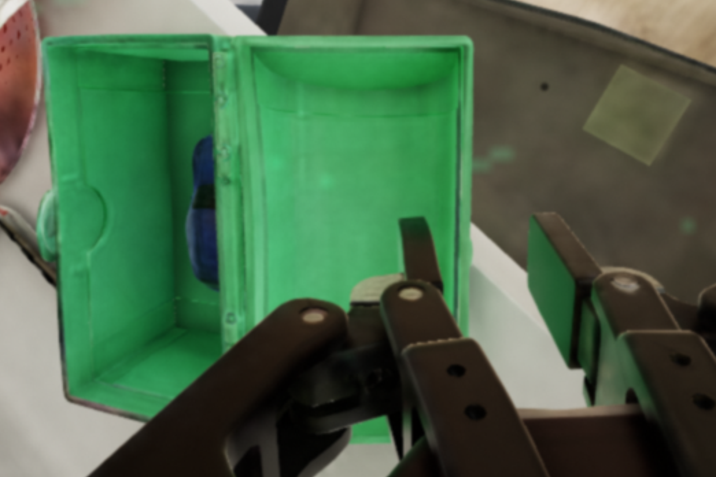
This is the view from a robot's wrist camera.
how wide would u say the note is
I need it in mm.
47 mm
